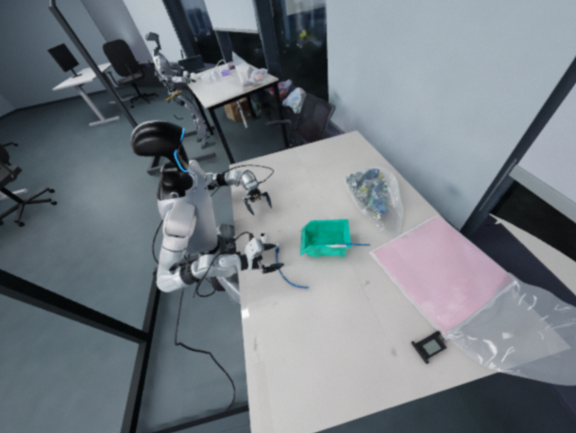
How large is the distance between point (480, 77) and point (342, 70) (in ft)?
3.322

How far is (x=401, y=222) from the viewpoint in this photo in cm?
85.6

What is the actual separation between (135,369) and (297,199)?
1355mm

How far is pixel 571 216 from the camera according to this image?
627 mm

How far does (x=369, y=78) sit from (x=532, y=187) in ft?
3.282

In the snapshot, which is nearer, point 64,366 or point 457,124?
point 457,124

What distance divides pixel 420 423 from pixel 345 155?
1336 mm

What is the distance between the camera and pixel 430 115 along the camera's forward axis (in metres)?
1.018

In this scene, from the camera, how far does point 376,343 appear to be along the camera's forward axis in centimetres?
61.0

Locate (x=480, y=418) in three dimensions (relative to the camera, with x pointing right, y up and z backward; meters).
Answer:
(0.879, -0.920, -1.012)

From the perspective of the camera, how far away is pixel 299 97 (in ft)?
7.030

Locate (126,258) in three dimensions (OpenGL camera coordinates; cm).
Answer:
(-145.0, -37.5, -201.1)

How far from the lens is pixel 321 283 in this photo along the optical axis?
74.9 cm

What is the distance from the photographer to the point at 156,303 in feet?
5.165

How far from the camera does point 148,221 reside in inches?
90.29

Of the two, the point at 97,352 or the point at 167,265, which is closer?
the point at 167,265

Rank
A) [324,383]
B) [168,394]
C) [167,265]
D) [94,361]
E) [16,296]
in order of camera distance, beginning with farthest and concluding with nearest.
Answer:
[94,361]
[168,394]
[16,296]
[167,265]
[324,383]
